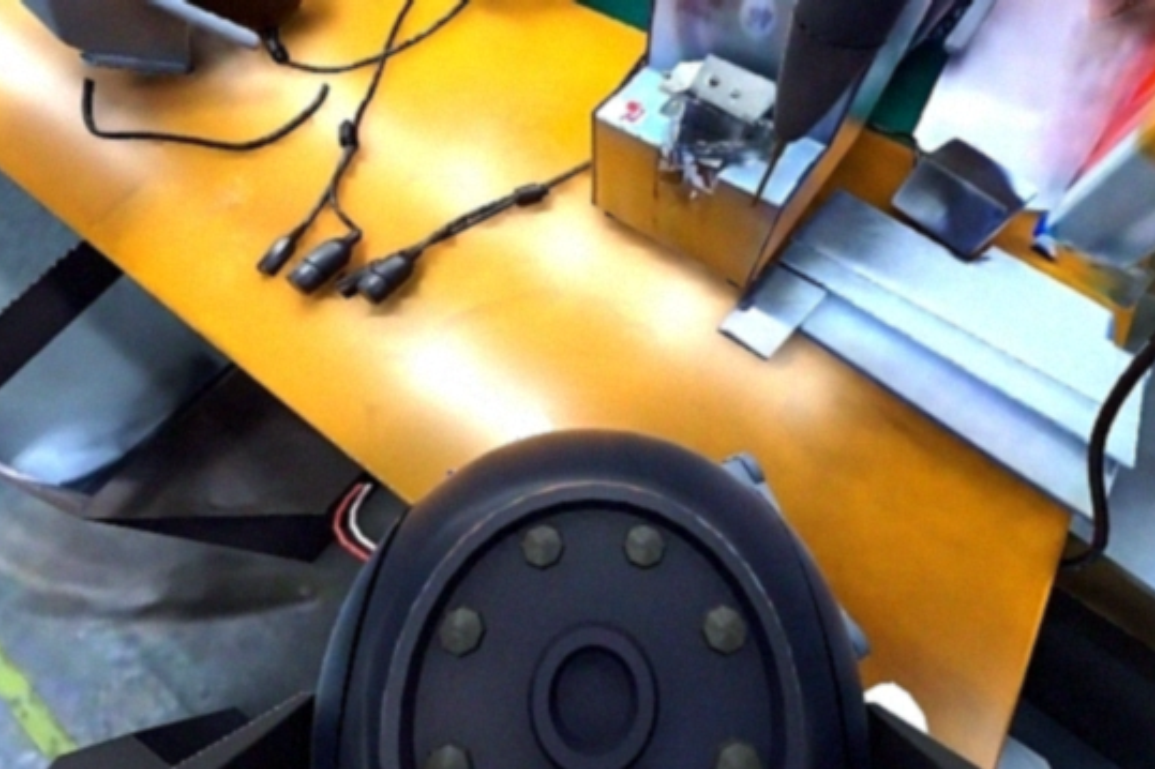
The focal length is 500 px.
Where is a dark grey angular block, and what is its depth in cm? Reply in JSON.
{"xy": [969, 185], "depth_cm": 31.6}
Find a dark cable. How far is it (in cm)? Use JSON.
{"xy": [298, 279], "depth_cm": 31.0}
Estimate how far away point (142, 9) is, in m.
0.363
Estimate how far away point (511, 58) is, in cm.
43.3
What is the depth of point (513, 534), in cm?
7.7
